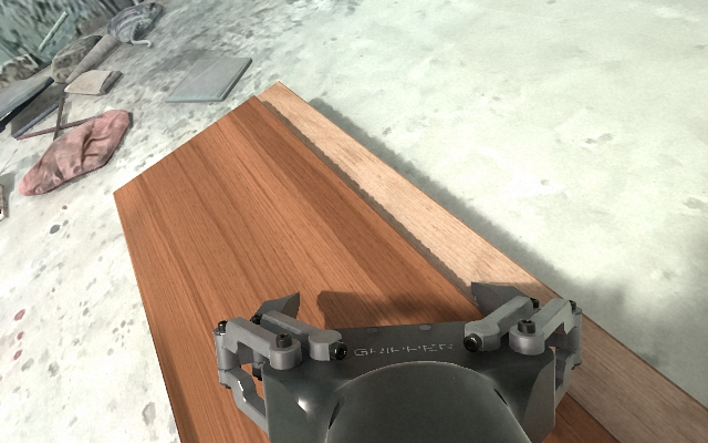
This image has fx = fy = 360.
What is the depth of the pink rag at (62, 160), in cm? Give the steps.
Real size ≈ 18.7 cm
Edge pixels: (20, 181), (129, 127)
Size in the image = √((129 − 20)² + (181 − 127)²) = 122 px
Depth = focal length × real size / size in the image = 360 × 18.7 / 122 = 55.2 cm
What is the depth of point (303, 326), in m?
0.13
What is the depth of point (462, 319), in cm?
19.8
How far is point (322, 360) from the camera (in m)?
0.11
